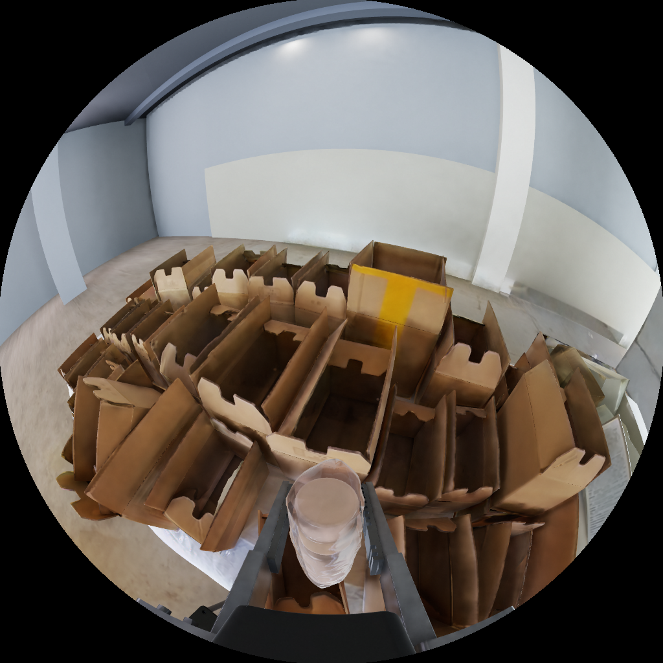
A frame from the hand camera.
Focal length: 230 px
Estimate the camera's range to point 383,427. I need it in mm.
About 308 mm.

Figure out whether the tilted brown box located at 98,403 or the pale pinkish cylinder located at 336,494 is nearer the camera.
The pale pinkish cylinder.

Need depth of point 509,500 from the camera. I need it in mm.
About 178 mm.

Assess if point 170,381 is at a larger distance from the camera than point 328,381. Return a boolean.
False

If I'm looking through this camera, how far away is point 550,427 in mm?
About 168 mm.

In three-dimensional space, how far apart are point 328,381 and the tilted brown box located at 98,403 in mm?
About 442 mm.

Determine whether point 512,421 is positioned at a distance of less than 410 mm from the camera. Return a boolean.
True

Tell me how far it is between point 509,500 and the pale pinkish cylinder located at 336,494. I need it in mm.
About 295 mm.

